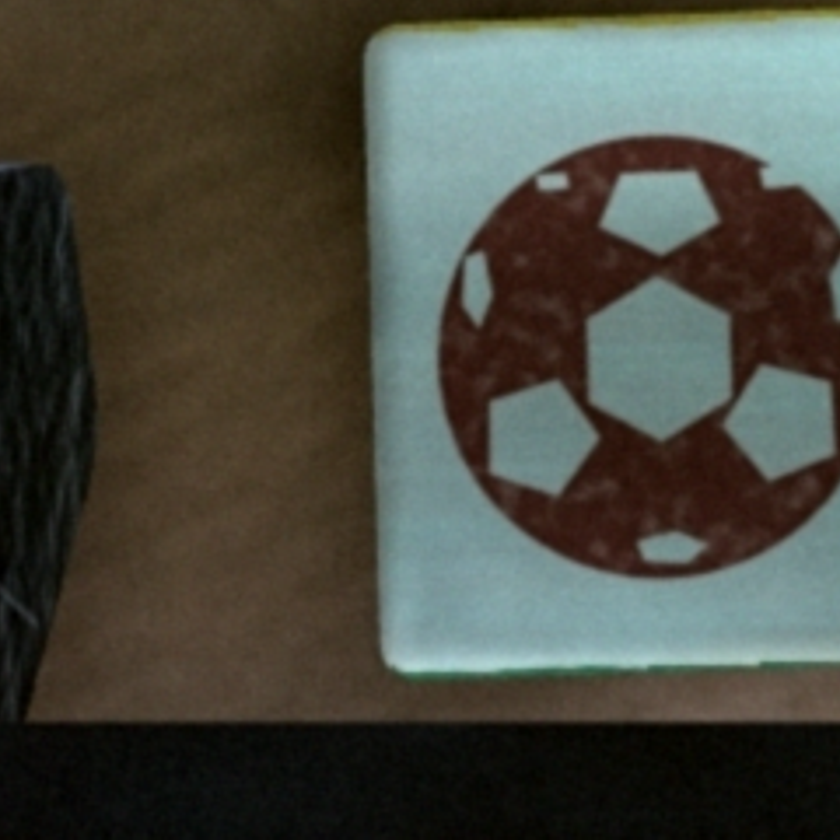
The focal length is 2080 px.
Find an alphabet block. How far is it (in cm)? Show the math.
Position in the image: (743, 316)
Edge pixels: (687, 14), (710, 667)
Span in the image = √((710 - 687)² + (667 - 14)²) = 653 px
Real span ≈ 3.0 cm
Distance = focal length × real span / span in the image = 2080 × 3.0 / 653 = 9.6 cm
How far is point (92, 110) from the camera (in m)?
0.126
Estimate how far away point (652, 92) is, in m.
0.095
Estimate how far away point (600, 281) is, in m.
0.095
